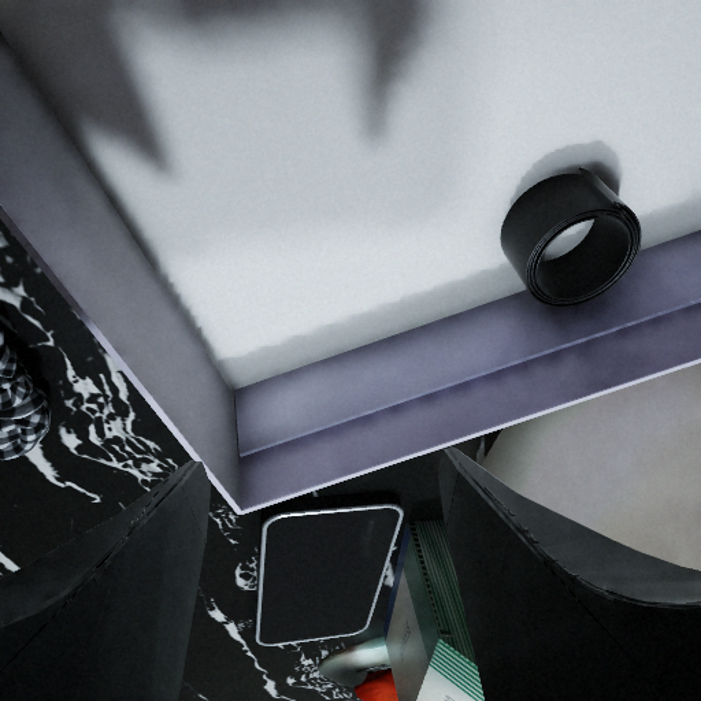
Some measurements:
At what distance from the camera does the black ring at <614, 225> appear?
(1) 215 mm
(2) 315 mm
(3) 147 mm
1
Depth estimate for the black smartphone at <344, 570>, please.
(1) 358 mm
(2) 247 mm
1
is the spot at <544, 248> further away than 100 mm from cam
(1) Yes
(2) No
1
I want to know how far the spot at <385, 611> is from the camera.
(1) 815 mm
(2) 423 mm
2
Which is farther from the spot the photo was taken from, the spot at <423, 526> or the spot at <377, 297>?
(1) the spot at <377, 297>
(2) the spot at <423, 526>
2
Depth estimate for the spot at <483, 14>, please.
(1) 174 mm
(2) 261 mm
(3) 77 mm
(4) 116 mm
1
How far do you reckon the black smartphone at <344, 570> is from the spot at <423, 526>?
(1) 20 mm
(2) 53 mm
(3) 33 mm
2
